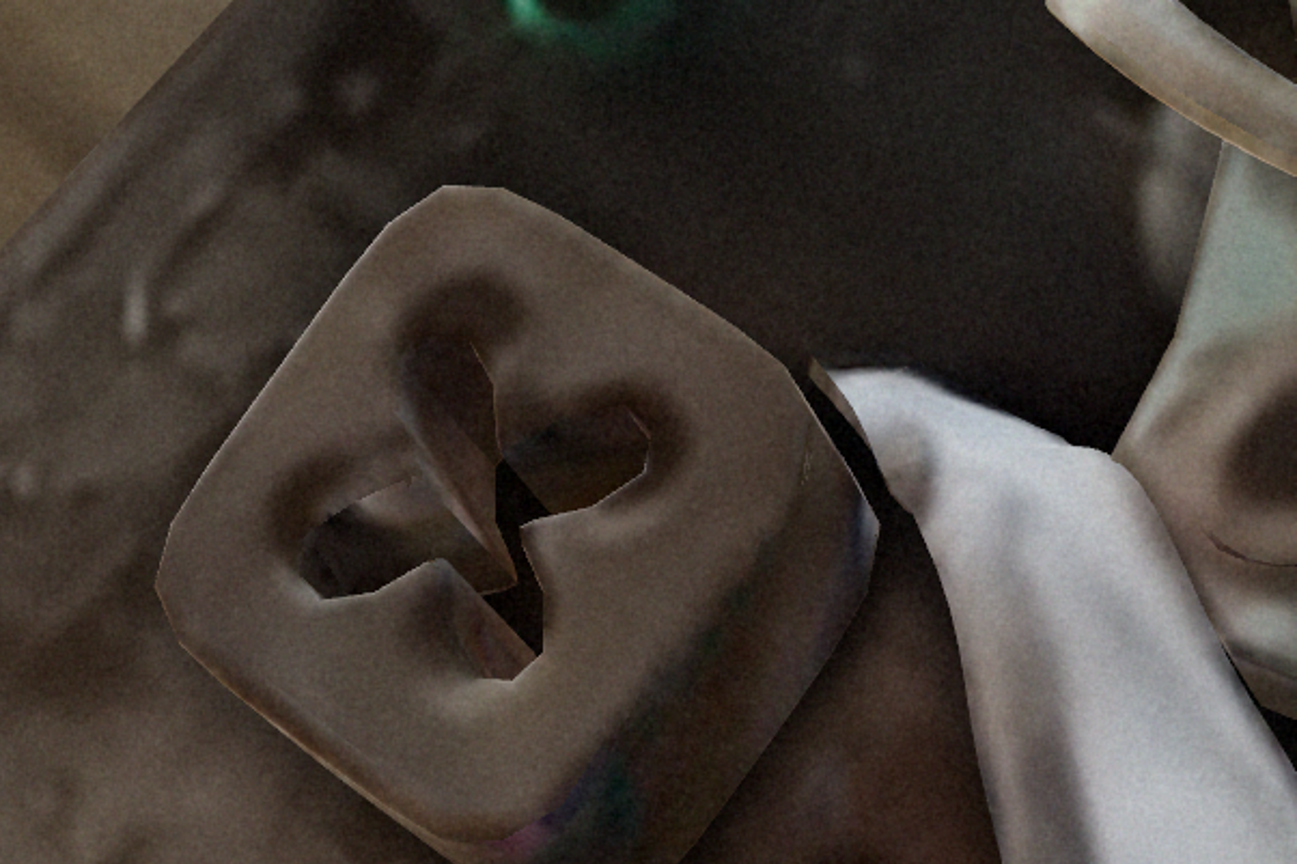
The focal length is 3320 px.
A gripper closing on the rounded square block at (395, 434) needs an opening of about 50mm.
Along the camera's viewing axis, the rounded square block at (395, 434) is 266mm out.
